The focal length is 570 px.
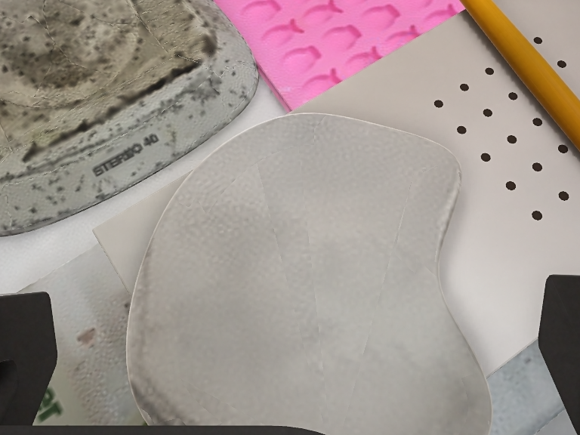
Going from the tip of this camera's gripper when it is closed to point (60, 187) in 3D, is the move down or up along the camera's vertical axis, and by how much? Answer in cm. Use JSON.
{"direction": "up", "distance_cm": 3.4}

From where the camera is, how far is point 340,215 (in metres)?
0.138

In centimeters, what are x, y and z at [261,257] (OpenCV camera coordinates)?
(-0.7, 1.0, 13.4)

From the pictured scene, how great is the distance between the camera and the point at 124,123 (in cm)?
30.4

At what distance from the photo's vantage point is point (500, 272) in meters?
0.141

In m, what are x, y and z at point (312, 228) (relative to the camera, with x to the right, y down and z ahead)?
(0.005, 0.003, 0.136)

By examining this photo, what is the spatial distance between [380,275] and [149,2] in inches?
10.28

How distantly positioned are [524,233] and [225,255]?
76 mm

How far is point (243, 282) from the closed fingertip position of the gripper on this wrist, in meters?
0.031

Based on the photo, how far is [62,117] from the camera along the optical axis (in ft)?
0.995

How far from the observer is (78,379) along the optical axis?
19.7 cm

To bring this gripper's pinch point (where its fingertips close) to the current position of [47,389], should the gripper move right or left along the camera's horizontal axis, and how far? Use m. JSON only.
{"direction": "left", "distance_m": 0.085}

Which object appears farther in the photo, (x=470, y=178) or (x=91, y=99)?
(x=91, y=99)

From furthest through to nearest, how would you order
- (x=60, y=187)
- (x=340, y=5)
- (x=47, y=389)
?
(x=340, y=5)
(x=60, y=187)
(x=47, y=389)

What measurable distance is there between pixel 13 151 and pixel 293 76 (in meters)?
0.157

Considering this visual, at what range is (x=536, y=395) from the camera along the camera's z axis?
194mm

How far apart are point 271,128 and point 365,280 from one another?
0.153 ft

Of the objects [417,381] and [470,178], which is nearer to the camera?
[417,381]

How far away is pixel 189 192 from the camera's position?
0.461 feet

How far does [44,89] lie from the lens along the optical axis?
0.309 metres

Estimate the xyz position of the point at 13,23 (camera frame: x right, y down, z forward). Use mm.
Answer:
(-160, -112, 326)

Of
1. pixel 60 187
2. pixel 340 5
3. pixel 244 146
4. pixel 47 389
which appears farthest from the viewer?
pixel 340 5

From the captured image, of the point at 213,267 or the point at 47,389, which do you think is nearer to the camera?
the point at 213,267

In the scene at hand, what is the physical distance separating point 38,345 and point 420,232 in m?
0.086

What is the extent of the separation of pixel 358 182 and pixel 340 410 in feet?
0.178

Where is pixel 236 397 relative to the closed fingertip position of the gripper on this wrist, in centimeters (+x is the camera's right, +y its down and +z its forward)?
(-1.3, 2.0, 1.9)

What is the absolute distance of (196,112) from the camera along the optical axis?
0.313 meters
